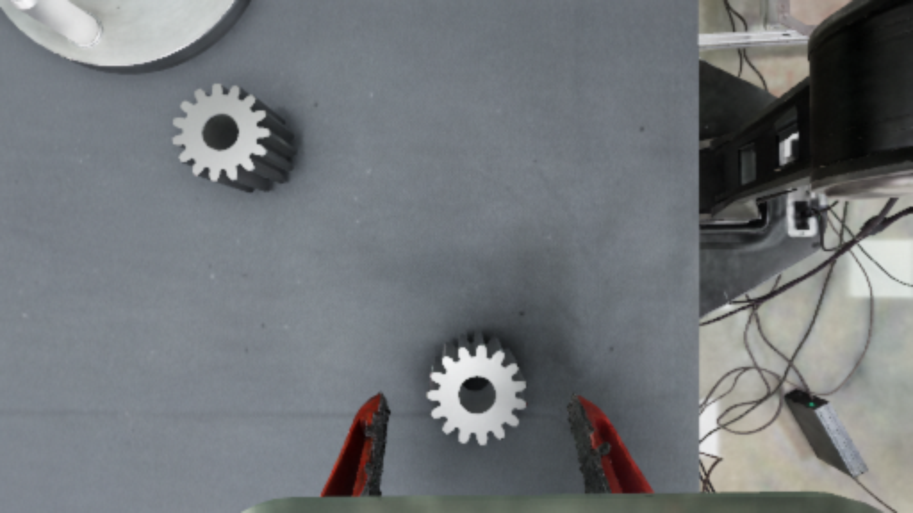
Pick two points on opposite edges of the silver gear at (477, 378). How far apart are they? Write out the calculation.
Real span ≈ 4.3 cm
Endpoints: (477, 333), (477, 437)
Span in pixels = 437 - 333 = 104 px
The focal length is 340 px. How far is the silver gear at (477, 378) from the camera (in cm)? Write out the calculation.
Depth = focal length × real span / span in pixels = 340 × 4.3 / 104 = 14.1 cm
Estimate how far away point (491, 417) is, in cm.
14.3
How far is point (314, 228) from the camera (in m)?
0.170
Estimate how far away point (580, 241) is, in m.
0.169
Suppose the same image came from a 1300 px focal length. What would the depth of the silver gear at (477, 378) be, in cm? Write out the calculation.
Depth = focal length × real span / span in pixels = 1300 × 4.3 / 104 = 53.8 cm
